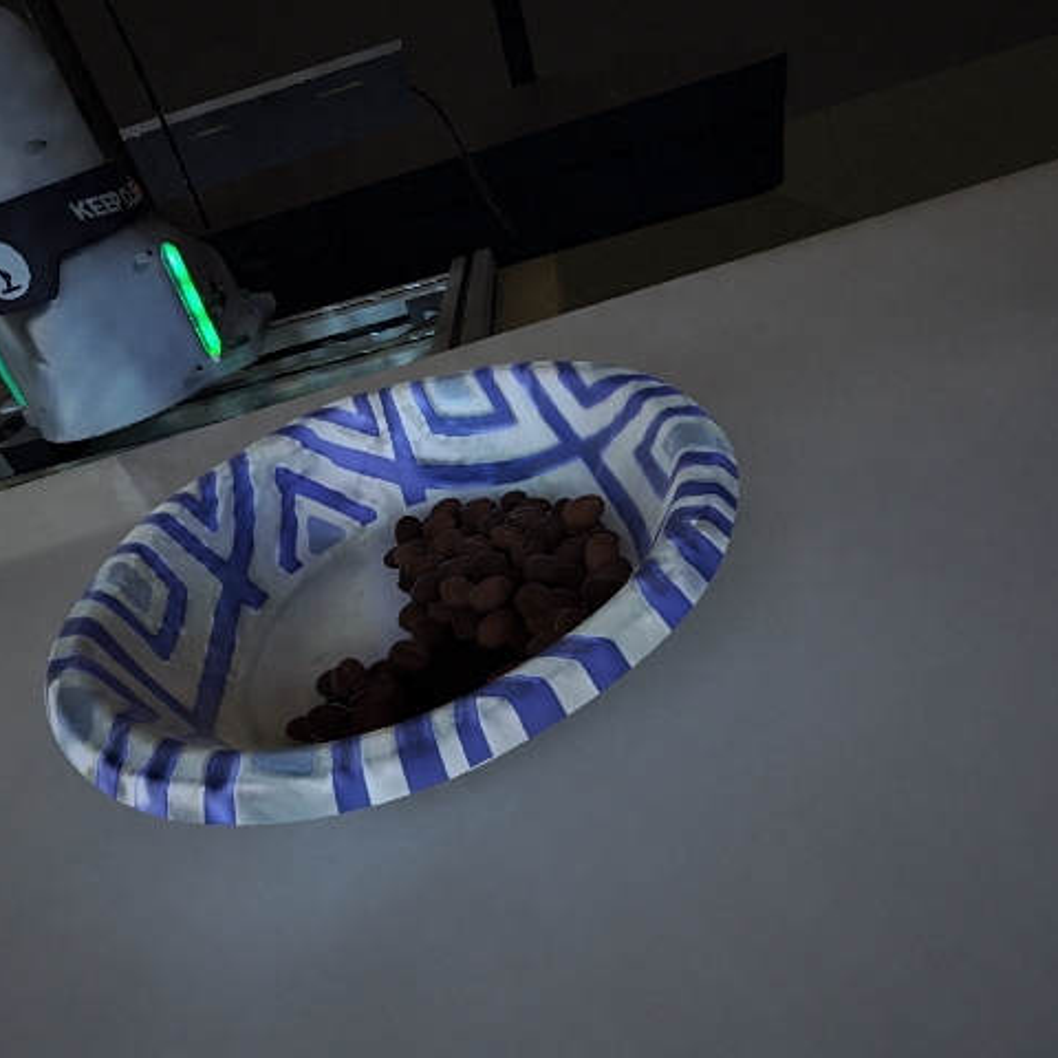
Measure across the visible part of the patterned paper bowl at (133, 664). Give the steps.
Physical size: about 13.8 cm
Edge pixels: (65, 753), (720, 425)
Size in the image = sqrt((720 - 65)^2 + (753 - 425)^2) = 733 px
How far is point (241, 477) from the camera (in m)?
0.214
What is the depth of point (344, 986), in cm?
12.3
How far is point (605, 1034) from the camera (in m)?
0.108
